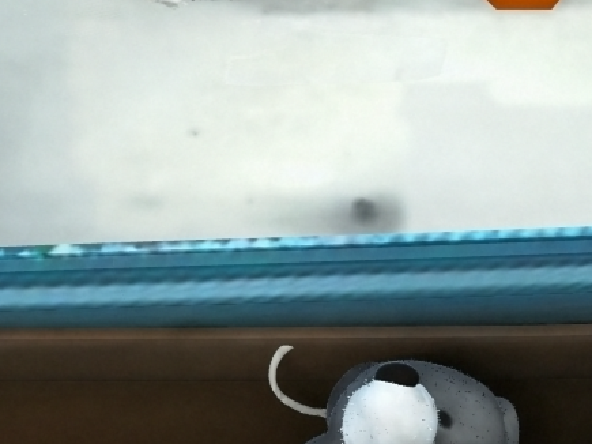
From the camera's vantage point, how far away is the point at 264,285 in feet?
0.544

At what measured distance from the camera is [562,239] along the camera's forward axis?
0.508ft

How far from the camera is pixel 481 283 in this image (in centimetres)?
16.2

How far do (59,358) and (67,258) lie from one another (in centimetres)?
3.5

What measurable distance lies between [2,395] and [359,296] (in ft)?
0.322

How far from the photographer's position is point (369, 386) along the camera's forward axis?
0.143 metres

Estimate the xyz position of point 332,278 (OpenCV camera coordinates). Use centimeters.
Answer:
(0.8, 1.2, 16.3)

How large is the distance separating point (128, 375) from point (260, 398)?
0.033m

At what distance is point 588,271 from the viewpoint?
0.158 m

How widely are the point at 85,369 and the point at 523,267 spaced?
4.27 inches

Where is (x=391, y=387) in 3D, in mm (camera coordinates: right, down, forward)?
(17, 30, 140)

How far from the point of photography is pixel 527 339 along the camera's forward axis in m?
0.171

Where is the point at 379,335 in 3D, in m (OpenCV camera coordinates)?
(0.019, 0.025, 0.173)

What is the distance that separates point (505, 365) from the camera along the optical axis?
18.3cm

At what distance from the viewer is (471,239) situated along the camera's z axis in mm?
156

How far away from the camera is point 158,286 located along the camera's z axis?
16.8 centimetres
